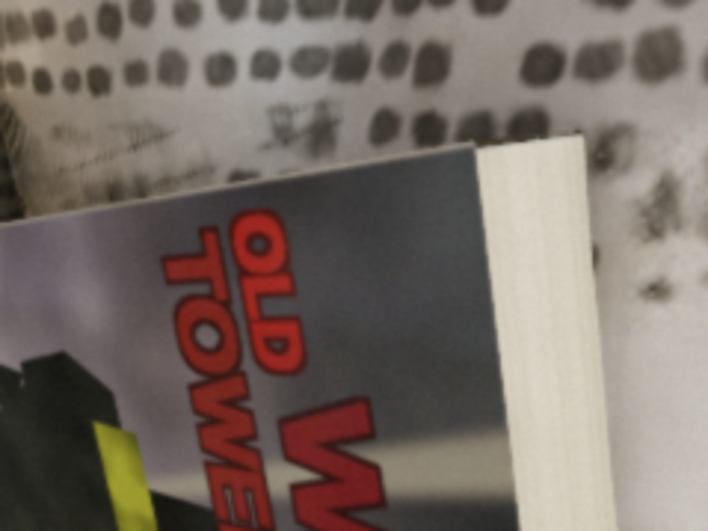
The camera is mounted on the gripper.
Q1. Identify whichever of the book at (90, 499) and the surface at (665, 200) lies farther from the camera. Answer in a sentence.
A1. The book at (90, 499) is the farther one.

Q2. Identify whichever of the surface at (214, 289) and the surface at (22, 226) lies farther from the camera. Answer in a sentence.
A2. The surface at (22, 226) is the farther one.

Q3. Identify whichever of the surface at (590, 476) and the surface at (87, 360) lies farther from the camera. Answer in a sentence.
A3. The surface at (87, 360) is the farther one.

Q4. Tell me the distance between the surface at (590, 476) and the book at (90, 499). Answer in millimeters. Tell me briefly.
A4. Approximately 81 mm.

